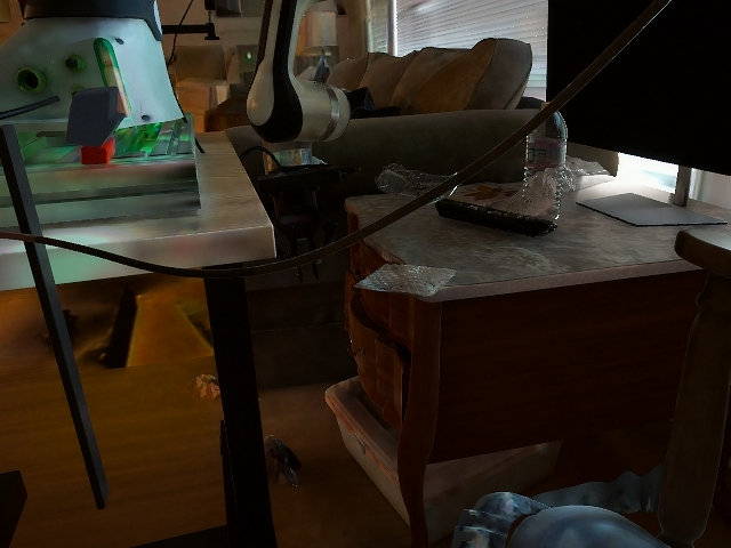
Judging by eye, pixel x=315, y=148 is one hundred twelve centimetres from the camera.
Between the square textured sheet at x=391, y=277 and pixel x=722, y=380, the greater distance from the camera belongs to the square textured sheet at x=391, y=277.
Out of pixel x=56, y=5 and pixel x=218, y=448, closest to the camera is pixel x=56, y=5.
The Euclidean distance from the square textured sheet at x=391, y=277 to pixel x=315, y=148 measures fifty-two centimetres.
Judging by eye, pixel x=110, y=515 is one hundred five centimetres from the camera.
The estimated depth of pixel x=643, y=437 from the camera is one hundred twenty-one centimetres.
The distance of pixel x=56, y=5 from pixel x=643, y=437 is about one hundred thirty-two centimetres.
